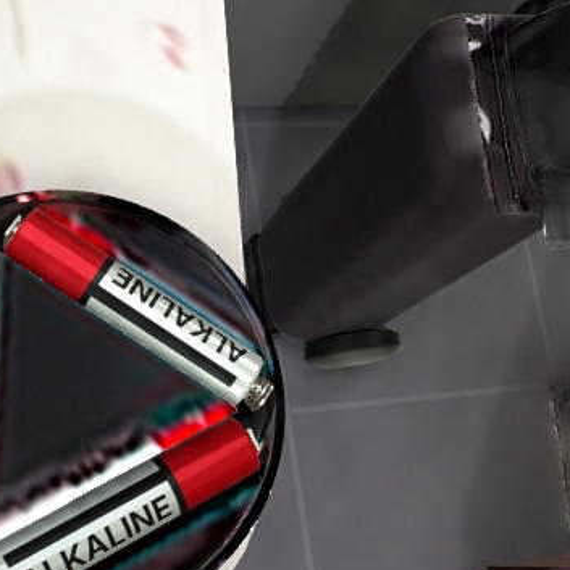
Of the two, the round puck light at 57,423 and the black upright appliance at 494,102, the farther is the black upright appliance.
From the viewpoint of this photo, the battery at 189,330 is 14 cm away.
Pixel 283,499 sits 130 cm from the camera.
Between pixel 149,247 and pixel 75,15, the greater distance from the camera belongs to pixel 75,15.
